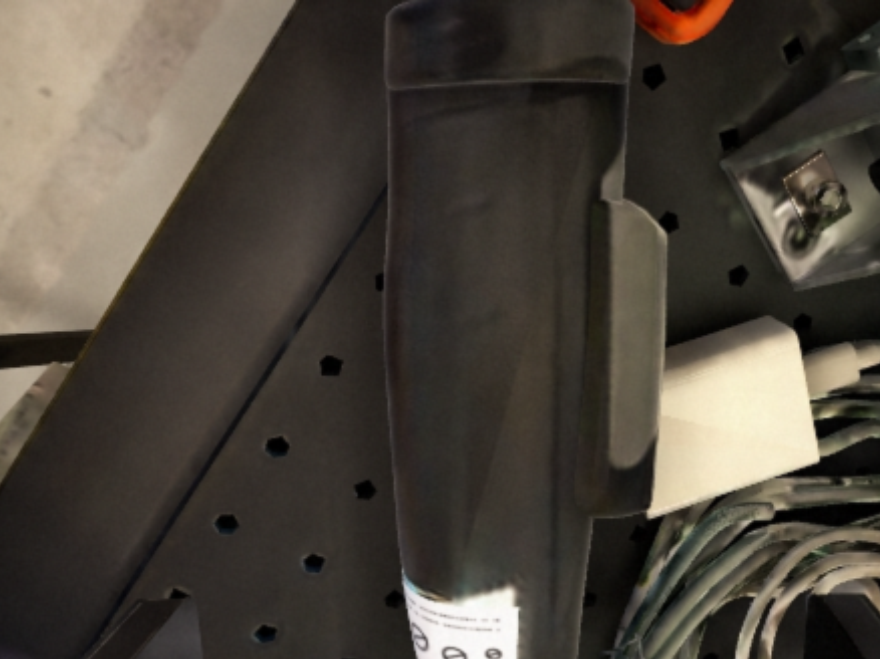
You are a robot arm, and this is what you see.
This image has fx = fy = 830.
[request] Work out how the tool tip must move in its own frame to touch the black cylindrical handle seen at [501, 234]. In cm, please.
[reply] left: 0.2, then up: 5.9, then forward: 3.3
[request] How far in front of the end effector tip, along its axis, is the white power adapter? In cm, please. Digits only.
[reply] 7.7
[request] To center the white power adapter on the gripper's axis, what sideways and vertical motion is required? In cm, please.
[reply] right: 6.0, then up: 1.0
[request] Which is in closer range of the fingertips, point [360, 9] or point [457, 477]?
[reply] point [457, 477]
